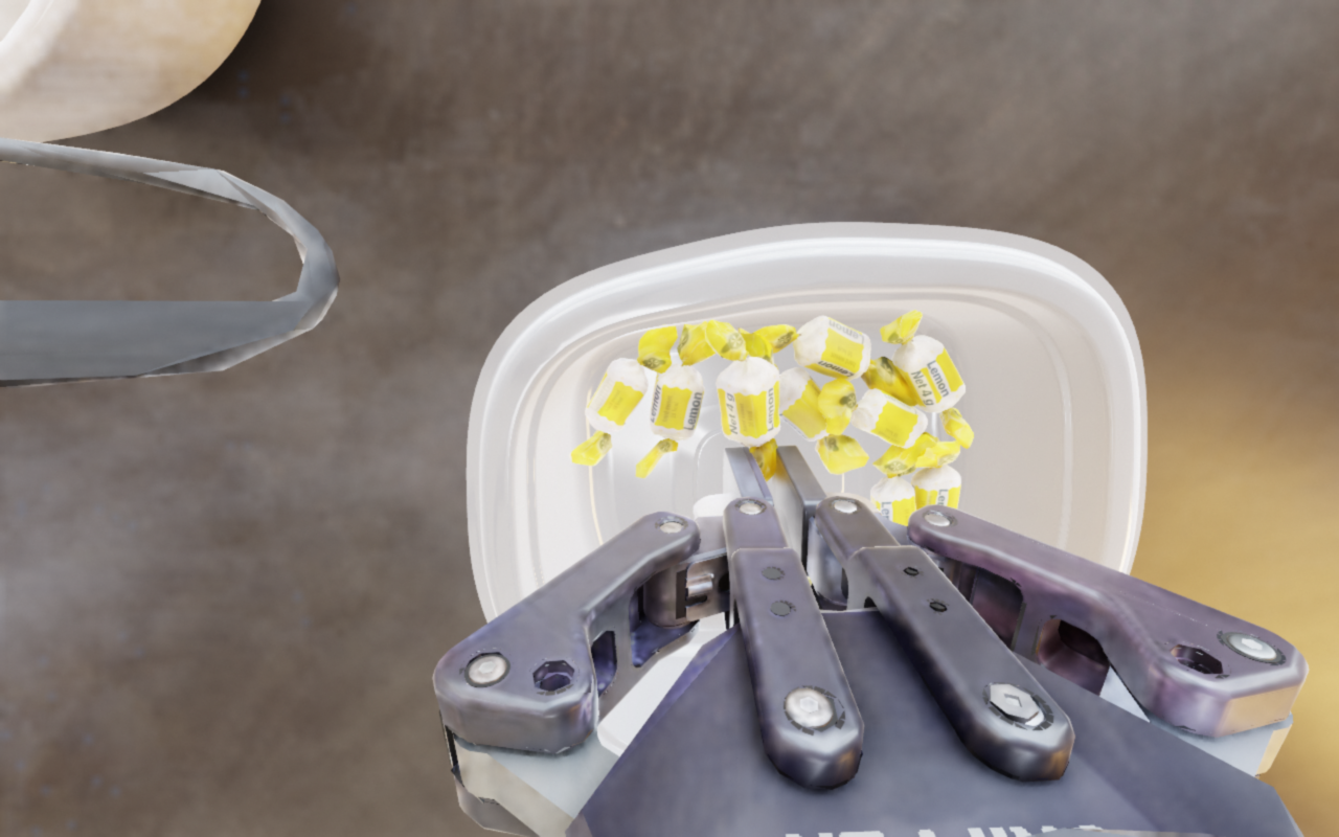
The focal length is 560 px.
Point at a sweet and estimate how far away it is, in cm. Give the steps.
Location: (738, 401)
Opposite edges: (719, 404), (779, 393)
Span in pixels = √((779 − 719)² + (404 − 393)²) = 61 px
Actual span ≈ 1.6 cm
Distance from the camera = focal length × actual span / span in pixels = 560 × 1.6 / 61 = 14.7 cm
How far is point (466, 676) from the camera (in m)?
0.08
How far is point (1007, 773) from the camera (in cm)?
6.5
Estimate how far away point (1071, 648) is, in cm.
10.9
